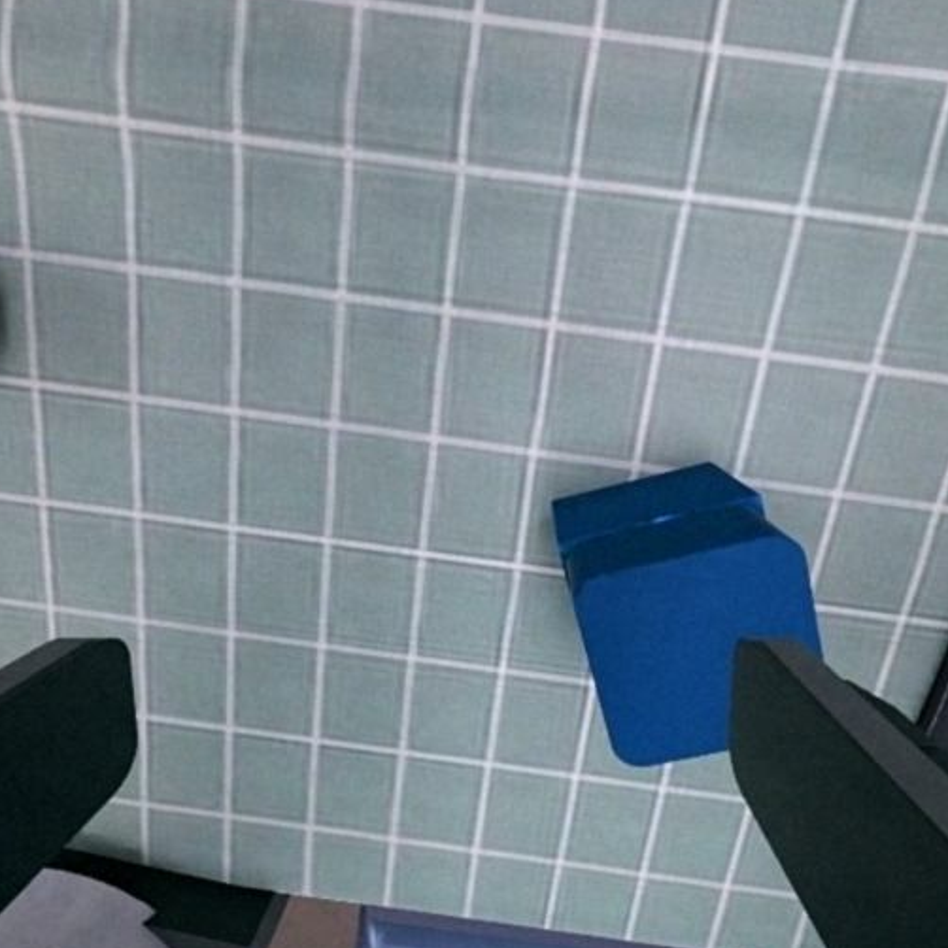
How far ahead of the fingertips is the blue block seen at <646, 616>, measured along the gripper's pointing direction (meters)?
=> The blue block seen at <646, 616>: 0.049 m.
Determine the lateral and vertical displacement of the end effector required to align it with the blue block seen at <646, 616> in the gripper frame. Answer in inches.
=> Shift 1.8 in to the right and 0.7 in down.
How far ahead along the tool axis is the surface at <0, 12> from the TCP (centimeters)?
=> About 10.2 cm along the axis.
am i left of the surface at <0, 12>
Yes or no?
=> no
